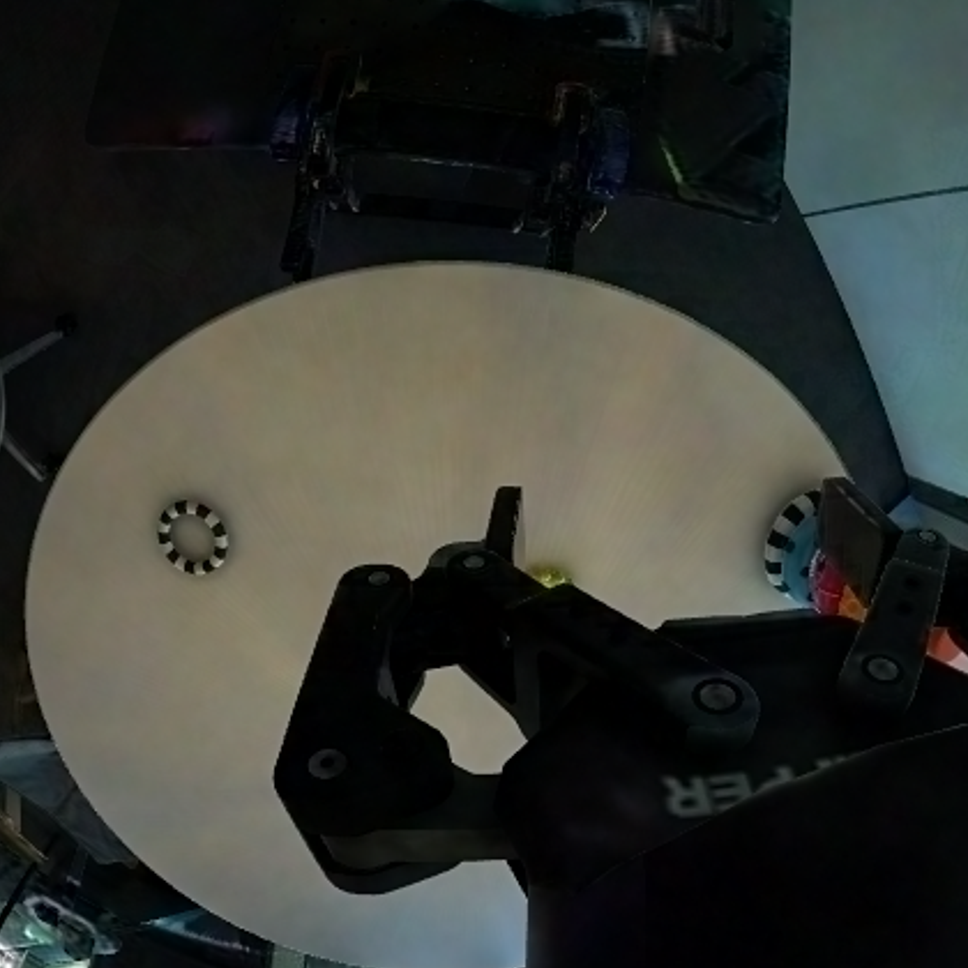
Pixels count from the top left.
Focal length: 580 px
Operator: Is the closest approach of the TCP's axis to pixel [522, 351] within 3cm? True or false?
Robot: false
Operator: Is the closest approach of the TCP's axis to pixel [727, 372] within 4.7cm? True or false?
Robot: false
Operator: alignment move for pixel [549, 97]? Use centimetres.
Robot: 4cm left; 19cm up
Operator: Along the approach axis only, how far from the fingertips to pixel [522, 351]? Use centimetres.
Robot: 25cm
Operator: How far is pixel [727, 372] in front of your fingers, counting only the direction they point? Use centimetres.
Robot: 28cm
